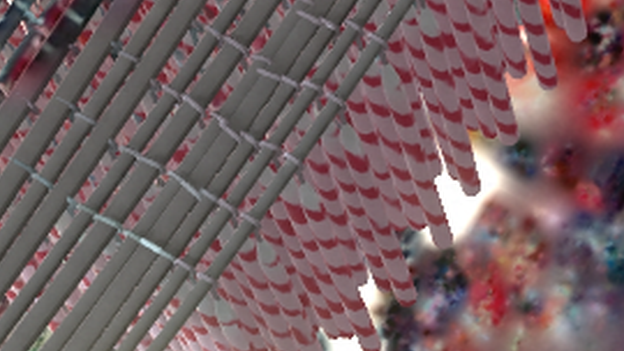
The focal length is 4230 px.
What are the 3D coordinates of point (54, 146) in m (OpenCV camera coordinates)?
(-0.148, -0.017, 2.433)

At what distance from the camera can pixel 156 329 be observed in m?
2.52

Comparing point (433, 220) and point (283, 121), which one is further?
point (433, 220)

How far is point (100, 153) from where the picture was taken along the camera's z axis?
2.35m

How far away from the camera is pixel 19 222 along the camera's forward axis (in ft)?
7.67

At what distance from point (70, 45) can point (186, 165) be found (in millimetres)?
102

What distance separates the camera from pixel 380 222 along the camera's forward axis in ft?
8.23

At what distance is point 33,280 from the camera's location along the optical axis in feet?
7.62

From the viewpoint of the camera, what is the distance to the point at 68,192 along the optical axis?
2.34 metres

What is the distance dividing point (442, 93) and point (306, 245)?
0.406 feet

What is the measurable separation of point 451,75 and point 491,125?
17.2 cm

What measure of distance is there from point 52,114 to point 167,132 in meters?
0.07

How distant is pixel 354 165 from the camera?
2.42 m

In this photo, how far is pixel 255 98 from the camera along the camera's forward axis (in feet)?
7.71

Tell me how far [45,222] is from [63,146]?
0.05m

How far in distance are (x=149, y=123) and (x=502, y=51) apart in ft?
1.24

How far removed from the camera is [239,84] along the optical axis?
235.4 centimetres

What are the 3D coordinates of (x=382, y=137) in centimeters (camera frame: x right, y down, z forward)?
(4.2, -2.3, 250.8)

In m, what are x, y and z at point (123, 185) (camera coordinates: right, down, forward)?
(-0.104, 0.006, 2.341)
